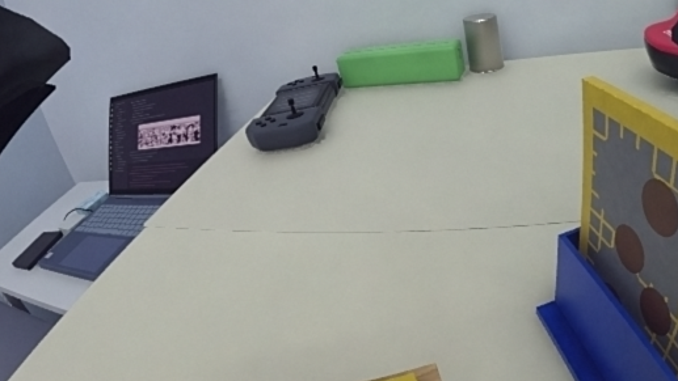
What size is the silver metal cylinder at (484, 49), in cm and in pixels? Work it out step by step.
True span ≈ 8.6 cm
Edges: (479, 14), (488, 73)
Apparent span = √((488 - 479)² + (73 - 14)²) = 60 px
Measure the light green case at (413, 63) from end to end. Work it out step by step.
True span ≈ 19.5 cm
Edges: (338, 71), (464, 58)
Apparent span = √((464 - 338)² + (71 - 58)²) = 127 px
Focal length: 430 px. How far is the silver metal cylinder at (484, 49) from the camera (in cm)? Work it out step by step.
Depth = focal length × true span / apparent span = 430 × 8.6 / 60 = 61.6 cm
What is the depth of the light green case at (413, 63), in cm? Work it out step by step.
Depth = focal length × true span / apparent span = 430 × 19.5 / 127 = 66.0 cm
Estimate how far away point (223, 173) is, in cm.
49.4
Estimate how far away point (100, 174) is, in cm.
106.8
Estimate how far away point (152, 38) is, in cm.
80.8
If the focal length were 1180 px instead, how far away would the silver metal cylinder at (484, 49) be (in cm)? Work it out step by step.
Depth = focal length × true span / apparent span = 1180 × 8.6 / 60 = 169.1 cm
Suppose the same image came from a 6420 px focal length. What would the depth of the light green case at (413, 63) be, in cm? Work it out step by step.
Depth = focal length × true span / apparent span = 6420 × 19.5 / 127 = 985.7 cm
